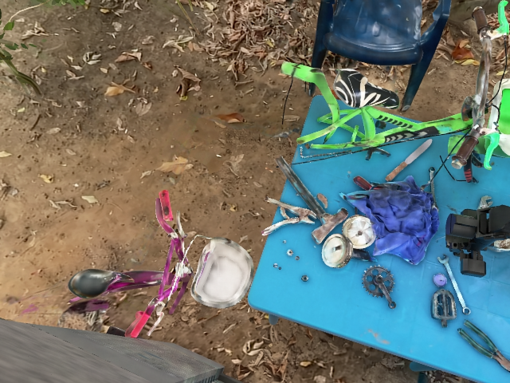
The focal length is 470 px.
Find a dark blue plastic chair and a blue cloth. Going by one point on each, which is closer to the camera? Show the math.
Dark blue plastic chair: at (345, 25), depth ≈ 207.8 cm
Blue cloth: at (414, 212), depth ≈ 137.3 cm
Compare the depths: 137.3 < 207.8
Closer: blue cloth
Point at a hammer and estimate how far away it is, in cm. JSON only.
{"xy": [341, 215], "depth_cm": 143.1}
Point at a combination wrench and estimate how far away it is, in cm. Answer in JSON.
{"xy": [457, 292], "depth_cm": 135.7}
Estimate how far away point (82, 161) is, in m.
2.33
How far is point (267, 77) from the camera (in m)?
2.45
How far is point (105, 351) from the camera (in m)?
0.89
